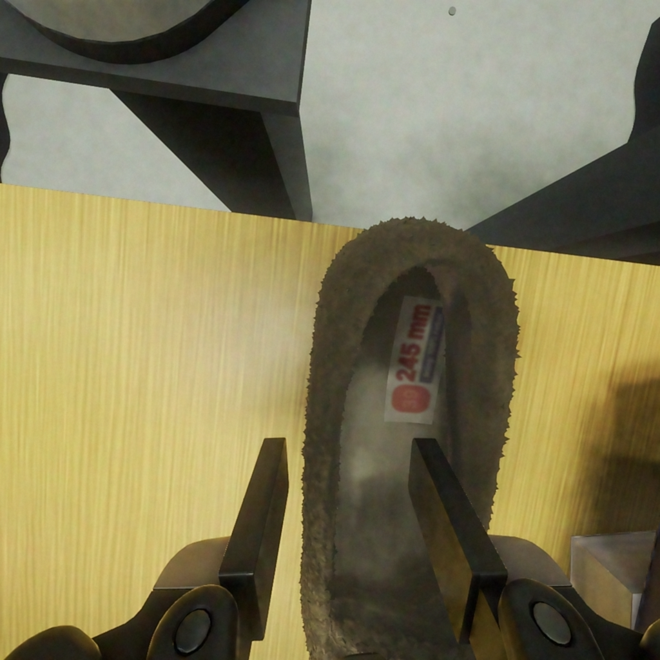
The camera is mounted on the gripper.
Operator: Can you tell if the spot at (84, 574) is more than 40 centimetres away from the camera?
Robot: no
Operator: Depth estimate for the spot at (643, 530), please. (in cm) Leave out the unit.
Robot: 17.6
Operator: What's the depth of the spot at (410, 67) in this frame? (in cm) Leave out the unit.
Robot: 83.6
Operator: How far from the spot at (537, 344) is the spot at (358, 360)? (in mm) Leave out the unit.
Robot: 118
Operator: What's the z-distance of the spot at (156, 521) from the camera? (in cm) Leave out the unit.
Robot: 17.1
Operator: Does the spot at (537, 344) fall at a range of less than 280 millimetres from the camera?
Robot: yes
